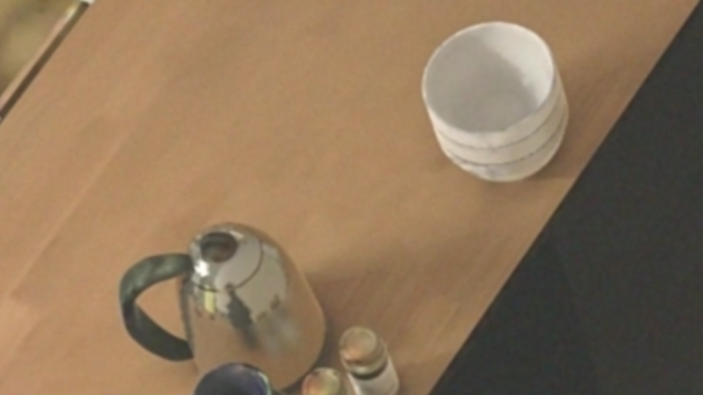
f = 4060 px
[request] From where this photo was taken, how far away is the silver kettle at 281,335 (feet)?
[reply] The distance from the camera to the silver kettle at 281,335 is 14.6 feet.
[request] Please give distance of the white bowl at 516,94 from the silver kettle at 281,335. Give it in feet.
[reply] distance from the white bowl at 516,94 to the silver kettle at 281,335 is roughly 1.3 feet
[request] From the camera, how far is the white bowl at 516,94 (feet)?
[reply] The estimated depth of the white bowl at 516,94 from the camera is 15.1 feet.
[request] How far away from the viewer does the surface at 410,198 sit (feet)?
[reply] Seen from the camera, the surface at 410,198 lies at a depth of 15.2 feet.
[request] Camera-to-surface at 689,242 range (feet)?
[reply] Measured from the camera, the surface at 689,242 is 18.5 feet away.
[request] From where this photo was taken, how far away is the surface at 393,392 (feet)?
[reply] Looking through the camera, the surface at 393,392 is about 14.7 feet away.
[request] which one closer to camera, the surface at 689,8 or the surface at 612,236?
[reply] Measured from the camera, the closer of the surface at 689,8 and the surface at 612,236 is the surface at 689,8.
[request] What's the camera depth reading for the surface at 289,6 (feet)?
[reply] In this image, the depth of the surface at 289,6 is roughly 15.8 feet.
